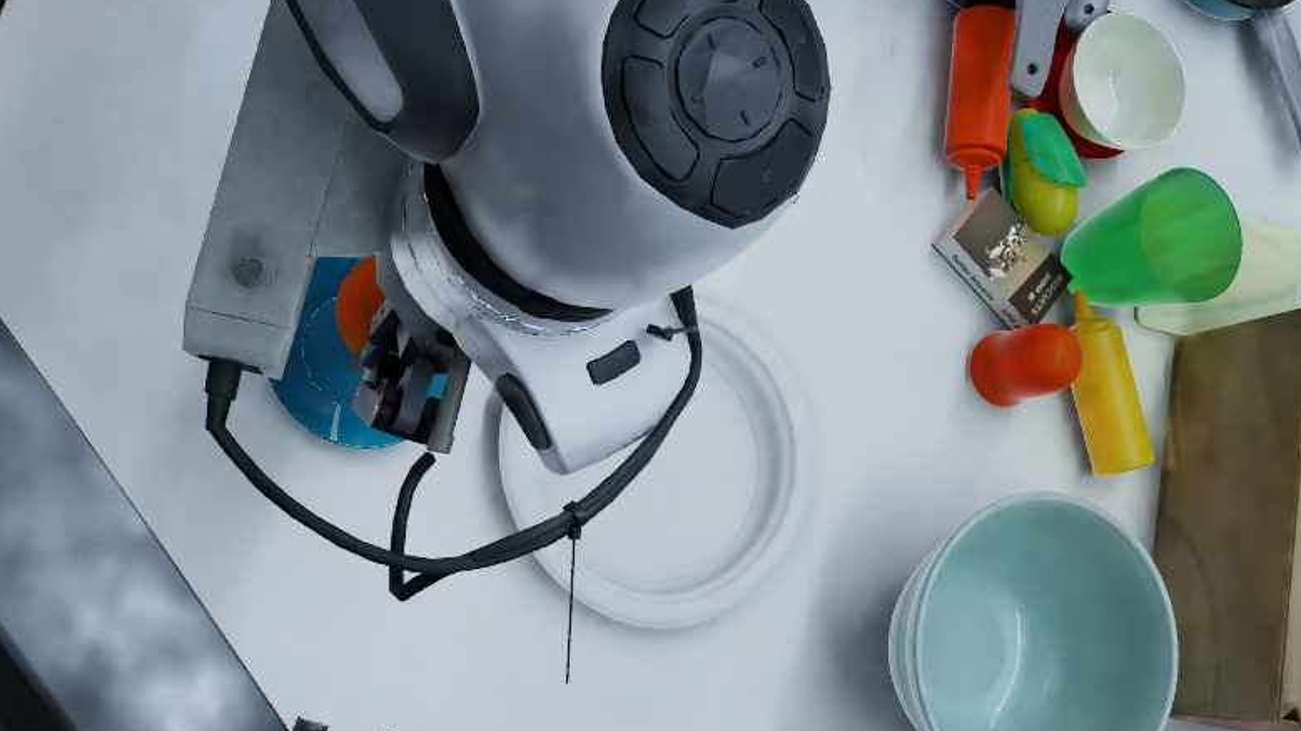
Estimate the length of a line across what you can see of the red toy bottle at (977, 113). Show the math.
Real span: about 11.2 cm
Endpoints: (971, 199), (986, 5)
Span in pixels = sqrt((986 - 971)^2 + (199 - 5)^2) = 195 px
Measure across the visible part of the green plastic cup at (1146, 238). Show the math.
Real span: about 6.9 cm
Endpoints: (1125, 195), (1179, 303)
Span in pixels = sqrt((1179 - 1125)^2 + (303 - 195)^2) = 121 px
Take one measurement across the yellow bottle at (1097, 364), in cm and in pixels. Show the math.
Real span: about 11.1 cm
Endpoints: (1078, 290), (1125, 472)
Span in pixels = sqrt((1125 - 1078)^2 + (472 - 290)^2) = 188 px
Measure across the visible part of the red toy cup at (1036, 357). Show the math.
Real span: about 6.5 cm
Endpoints: (972, 379), (1080, 343)
Span in pixels = sqrt((1080 - 972)^2 + (379 - 343)^2) = 114 px
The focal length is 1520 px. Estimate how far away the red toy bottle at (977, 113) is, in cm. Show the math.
Depth = focal length * real span / span in pixels = 1520 * 11.2 / 195 = 87.3 cm
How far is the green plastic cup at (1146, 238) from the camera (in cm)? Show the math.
Depth = focal length * real span / span in pixels = 1520 * 6.9 / 121 = 86.7 cm
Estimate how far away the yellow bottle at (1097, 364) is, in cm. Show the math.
Depth = focal length * real span / span in pixels = 1520 * 11.1 / 188 = 89.7 cm
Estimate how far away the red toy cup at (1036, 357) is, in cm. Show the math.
Depth = focal length * real span / span in pixels = 1520 * 6.5 / 114 = 86.7 cm
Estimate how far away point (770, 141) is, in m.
0.39
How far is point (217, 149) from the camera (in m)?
0.74
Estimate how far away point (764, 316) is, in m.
0.84
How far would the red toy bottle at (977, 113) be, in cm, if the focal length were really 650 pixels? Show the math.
Depth = focal length * real span / span in pixels = 650 * 11.2 / 195 = 37.3 cm
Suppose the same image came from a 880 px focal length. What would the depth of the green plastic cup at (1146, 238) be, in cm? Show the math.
Depth = focal length * real span / span in pixels = 880 * 6.9 / 121 = 50.2 cm
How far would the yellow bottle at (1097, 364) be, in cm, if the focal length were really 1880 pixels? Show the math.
Depth = focal length * real span / span in pixels = 1880 * 11.1 / 188 = 111.0 cm
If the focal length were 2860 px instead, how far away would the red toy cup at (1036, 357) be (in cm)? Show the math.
Depth = focal length * real span / span in pixels = 2860 * 6.5 / 114 = 163.1 cm
